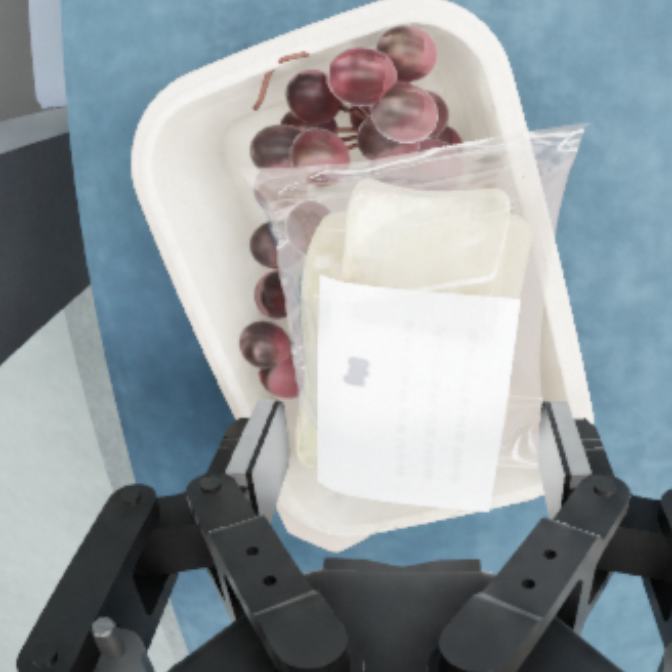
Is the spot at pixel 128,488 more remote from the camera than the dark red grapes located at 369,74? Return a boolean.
False
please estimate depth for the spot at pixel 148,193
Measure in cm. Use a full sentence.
The spot at pixel 148,193 appears at a camera distance of 21.1 cm.
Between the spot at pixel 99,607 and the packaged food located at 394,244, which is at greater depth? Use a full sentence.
In terms of distance to the camera, between the spot at pixel 99,607 and the packaged food located at 394,244 the larger belongs to the packaged food located at 394,244.
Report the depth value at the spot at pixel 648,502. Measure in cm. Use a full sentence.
The z-distance from the camera to the spot at pixel 648,502 is 13.9 cm.
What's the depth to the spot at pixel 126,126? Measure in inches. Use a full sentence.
Relative to the camera, the spot at pixel 126,126 sits at a depth of 10.2 in.
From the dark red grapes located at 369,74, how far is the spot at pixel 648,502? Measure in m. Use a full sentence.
From the dark red grapes located at 369,74 to the spot at pixel 648,502 it is 0.130 m.
